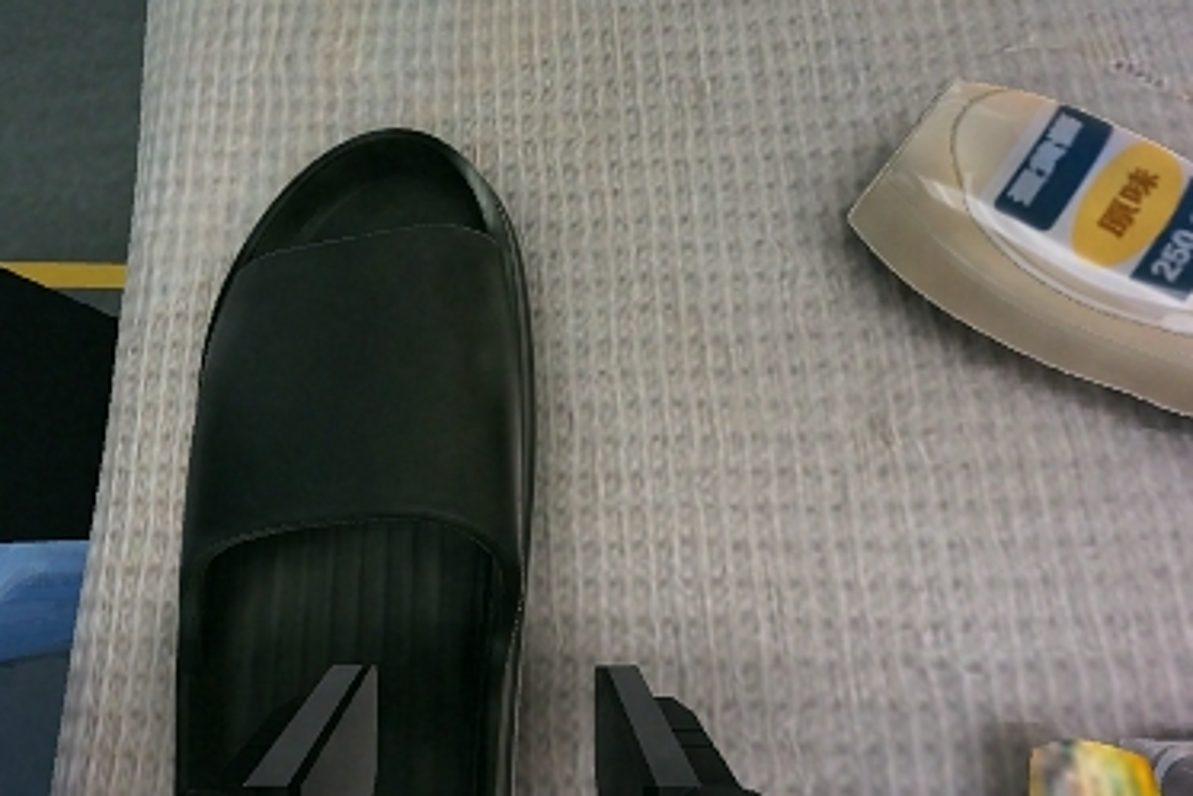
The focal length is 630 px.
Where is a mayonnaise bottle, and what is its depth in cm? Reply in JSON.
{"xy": [1098, 282], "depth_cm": 16.9}
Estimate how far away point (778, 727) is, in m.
0.188
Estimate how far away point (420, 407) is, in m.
0.162
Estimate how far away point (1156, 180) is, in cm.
17.3
